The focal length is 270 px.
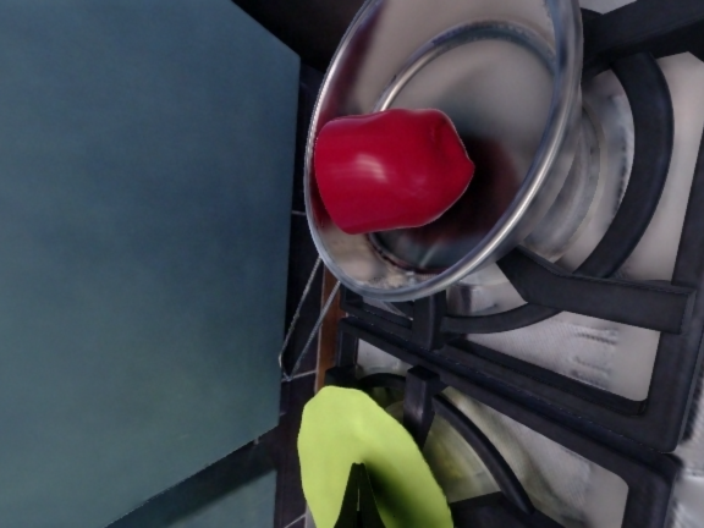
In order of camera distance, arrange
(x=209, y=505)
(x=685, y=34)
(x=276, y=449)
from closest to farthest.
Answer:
(x=685, y=34), (x=209, y=505), (x=276, y=449)

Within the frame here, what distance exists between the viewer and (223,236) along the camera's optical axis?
13.6 centimetres

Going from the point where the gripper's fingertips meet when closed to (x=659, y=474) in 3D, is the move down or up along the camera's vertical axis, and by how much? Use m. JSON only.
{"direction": "up", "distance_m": 0.049}

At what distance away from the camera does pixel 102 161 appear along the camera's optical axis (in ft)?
0.328

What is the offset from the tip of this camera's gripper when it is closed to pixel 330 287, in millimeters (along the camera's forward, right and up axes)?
(85, -20, 81)

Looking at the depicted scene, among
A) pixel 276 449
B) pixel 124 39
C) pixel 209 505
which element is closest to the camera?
pixel 124 39

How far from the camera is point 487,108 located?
0.086 m

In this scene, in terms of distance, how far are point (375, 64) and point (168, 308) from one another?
13.4 centimetres

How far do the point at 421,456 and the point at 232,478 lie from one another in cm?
13.3

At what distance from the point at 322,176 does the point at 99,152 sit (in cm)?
8.4

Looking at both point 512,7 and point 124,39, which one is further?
point 124,39

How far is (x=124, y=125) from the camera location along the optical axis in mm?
103

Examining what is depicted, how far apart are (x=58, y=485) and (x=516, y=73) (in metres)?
0.209

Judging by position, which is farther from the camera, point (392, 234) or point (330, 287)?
point (330, 287)

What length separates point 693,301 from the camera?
0.060 m

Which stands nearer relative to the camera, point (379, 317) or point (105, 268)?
point (105, 268)

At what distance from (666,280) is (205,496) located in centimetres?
22.4

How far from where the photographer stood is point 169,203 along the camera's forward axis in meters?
0.117

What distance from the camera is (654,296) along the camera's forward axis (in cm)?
6.0

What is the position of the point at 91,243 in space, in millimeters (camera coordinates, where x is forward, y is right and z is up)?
(101, -95, 8)

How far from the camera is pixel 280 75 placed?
0.488 feet

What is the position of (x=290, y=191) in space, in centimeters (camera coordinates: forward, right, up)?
(16.3, -3.6, 4.4)

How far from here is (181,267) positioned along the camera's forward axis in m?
0.124

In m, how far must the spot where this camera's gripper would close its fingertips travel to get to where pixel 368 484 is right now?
0.016

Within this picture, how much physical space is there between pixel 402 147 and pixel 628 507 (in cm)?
10.9

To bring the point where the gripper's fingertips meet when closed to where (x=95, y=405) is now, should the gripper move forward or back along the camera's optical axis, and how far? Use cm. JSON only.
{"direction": "back", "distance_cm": 2.3}

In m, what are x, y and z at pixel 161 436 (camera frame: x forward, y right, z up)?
(0.127, -0.087, -0.079)
